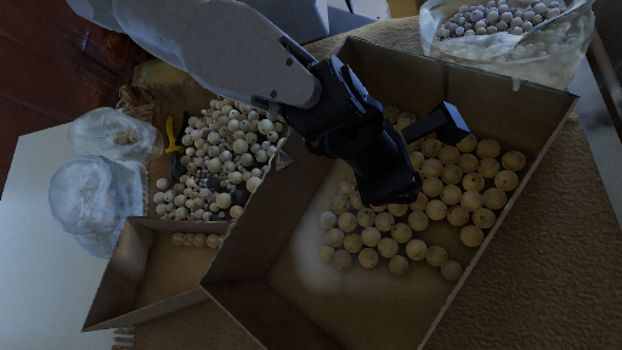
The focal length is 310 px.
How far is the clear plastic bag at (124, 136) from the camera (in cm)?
66.8
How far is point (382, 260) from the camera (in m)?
0.477
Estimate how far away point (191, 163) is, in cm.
66.8
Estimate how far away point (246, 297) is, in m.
0.434
